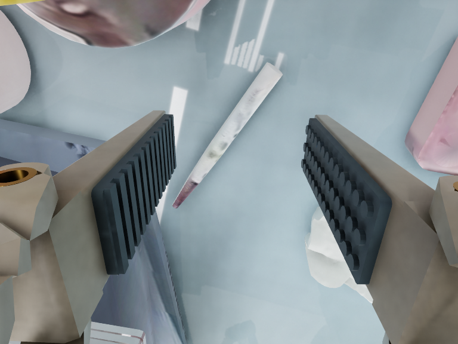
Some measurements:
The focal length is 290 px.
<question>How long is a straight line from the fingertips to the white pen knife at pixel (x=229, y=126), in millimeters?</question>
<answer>45 millimeters</answer>
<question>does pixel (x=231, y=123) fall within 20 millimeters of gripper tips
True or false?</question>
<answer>false</answer>
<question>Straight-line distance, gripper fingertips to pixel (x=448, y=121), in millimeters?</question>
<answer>92 millimeters</answer>
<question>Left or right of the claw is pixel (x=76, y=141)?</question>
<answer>left</answer>
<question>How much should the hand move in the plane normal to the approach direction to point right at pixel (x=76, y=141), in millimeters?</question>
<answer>89 millimeters left, 19 millimeters down</answer>
